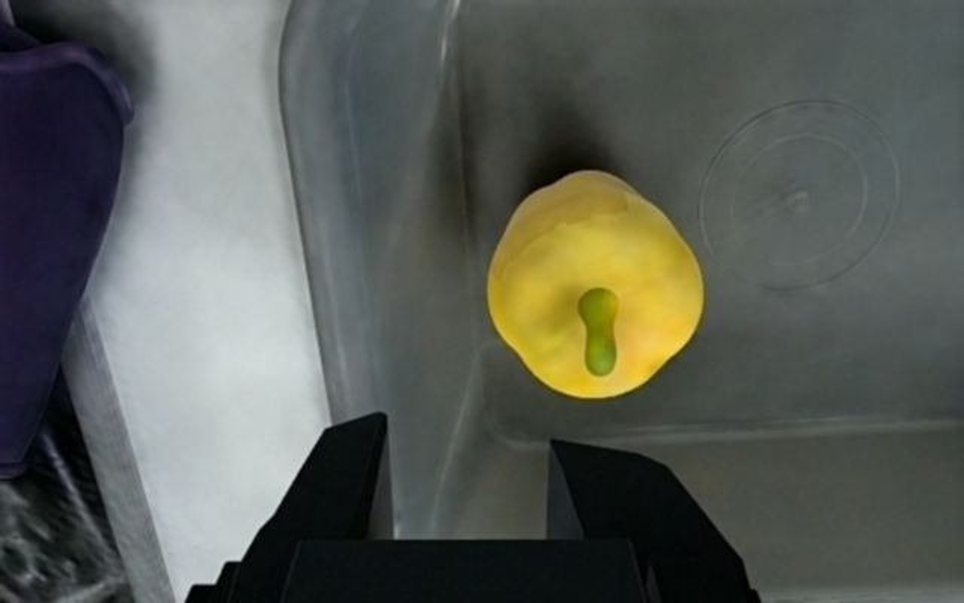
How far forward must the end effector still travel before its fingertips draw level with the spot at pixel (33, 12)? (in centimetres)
Estimated 4.8cm.
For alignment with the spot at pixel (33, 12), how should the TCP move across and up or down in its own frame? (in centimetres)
Just 8.3cm left and 7.1cm up.
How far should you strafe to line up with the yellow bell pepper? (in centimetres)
3.0cm right, more or less.
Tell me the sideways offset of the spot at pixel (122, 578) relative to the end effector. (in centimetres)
Best guess: 8.8cm left.
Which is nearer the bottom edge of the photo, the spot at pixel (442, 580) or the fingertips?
The spot at pixel (442, 580) is closer to the bottom edge than the fingertips.
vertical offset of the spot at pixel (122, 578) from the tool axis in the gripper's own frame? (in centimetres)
Move the gripper 6.2cm down.
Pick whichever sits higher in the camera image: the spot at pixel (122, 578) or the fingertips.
In the camera image, the fingertips appear higher than the spot at pixel (122, 578).
